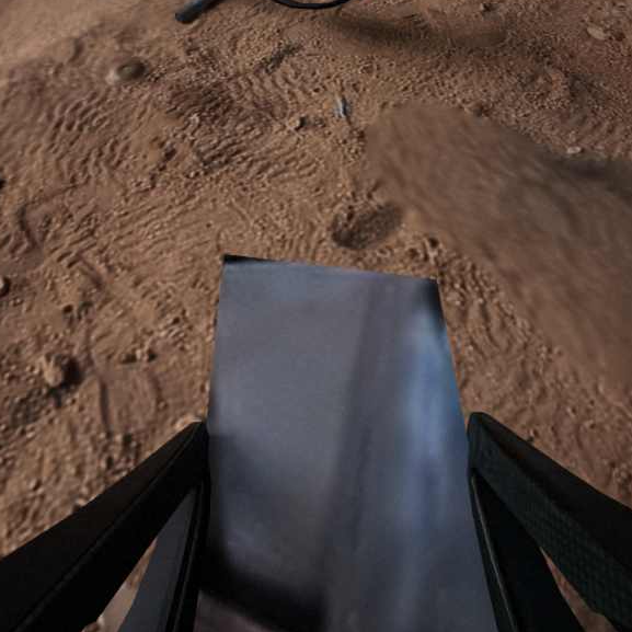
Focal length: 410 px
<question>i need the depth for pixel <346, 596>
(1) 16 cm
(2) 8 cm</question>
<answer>(2)</answer>
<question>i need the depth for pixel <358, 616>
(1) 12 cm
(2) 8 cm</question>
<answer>(2)</answer>
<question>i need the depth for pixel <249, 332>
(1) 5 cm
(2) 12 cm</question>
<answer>(2)</answer>
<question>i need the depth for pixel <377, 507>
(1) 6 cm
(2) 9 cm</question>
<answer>(2)</answer>
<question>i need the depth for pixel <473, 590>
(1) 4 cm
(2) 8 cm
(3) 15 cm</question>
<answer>(2)</answer>
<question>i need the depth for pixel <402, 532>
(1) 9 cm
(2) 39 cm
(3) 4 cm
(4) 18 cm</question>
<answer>(1)</answer>
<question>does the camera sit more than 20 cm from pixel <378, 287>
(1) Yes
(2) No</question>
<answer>(2)</answer>
